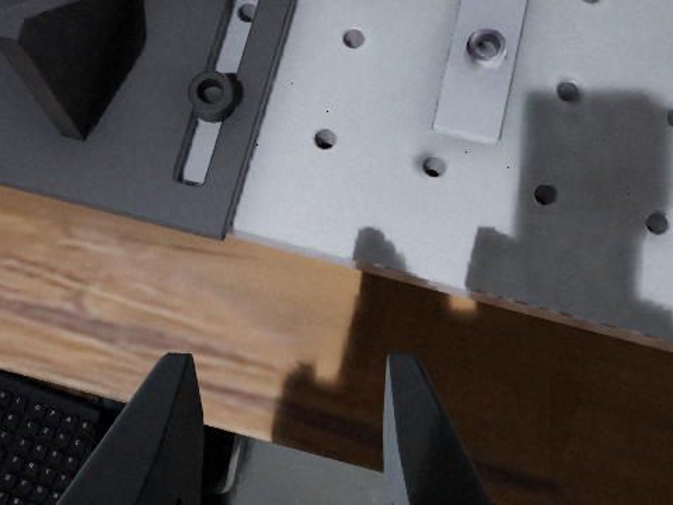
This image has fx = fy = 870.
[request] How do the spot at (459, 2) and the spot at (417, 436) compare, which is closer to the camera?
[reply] the spot at (417, 436)
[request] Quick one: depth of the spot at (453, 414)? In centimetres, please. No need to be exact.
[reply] 20 centimetres
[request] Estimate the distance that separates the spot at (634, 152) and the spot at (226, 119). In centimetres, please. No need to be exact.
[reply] 9 centimetres
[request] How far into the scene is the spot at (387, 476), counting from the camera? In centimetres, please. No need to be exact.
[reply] 9 centimetres
